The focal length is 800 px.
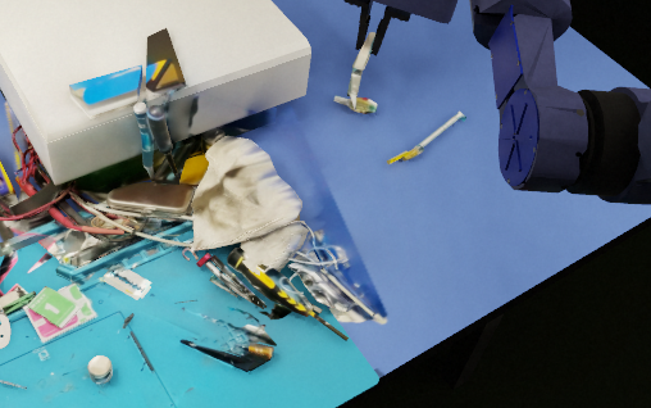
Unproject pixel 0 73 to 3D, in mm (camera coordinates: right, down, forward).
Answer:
(-310, -124, 751)

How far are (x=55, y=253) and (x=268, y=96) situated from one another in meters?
0.254

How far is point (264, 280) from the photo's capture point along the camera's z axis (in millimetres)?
704

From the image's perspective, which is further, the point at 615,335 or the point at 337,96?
the point at 615,335

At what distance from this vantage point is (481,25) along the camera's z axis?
541mm

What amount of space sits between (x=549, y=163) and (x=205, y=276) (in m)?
0.362

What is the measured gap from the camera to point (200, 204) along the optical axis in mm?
742

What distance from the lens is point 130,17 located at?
2.545 ft

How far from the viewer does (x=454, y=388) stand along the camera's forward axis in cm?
151.1

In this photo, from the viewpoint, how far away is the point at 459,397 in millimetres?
1509

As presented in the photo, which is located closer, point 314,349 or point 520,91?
point 520,91

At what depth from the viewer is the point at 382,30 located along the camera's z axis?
83.6cm

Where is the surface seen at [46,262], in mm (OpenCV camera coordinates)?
(-253, 53, 718)

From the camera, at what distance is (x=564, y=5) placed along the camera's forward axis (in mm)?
524

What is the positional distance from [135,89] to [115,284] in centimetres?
17.4

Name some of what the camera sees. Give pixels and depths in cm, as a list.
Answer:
- white box (246, 42): 77.1 cm
- black yellow handled screwdriver (269, 285): 70.2 cm
- white cloth rag (263, 211): 73.0 cm

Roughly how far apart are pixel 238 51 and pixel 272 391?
0.318 meters
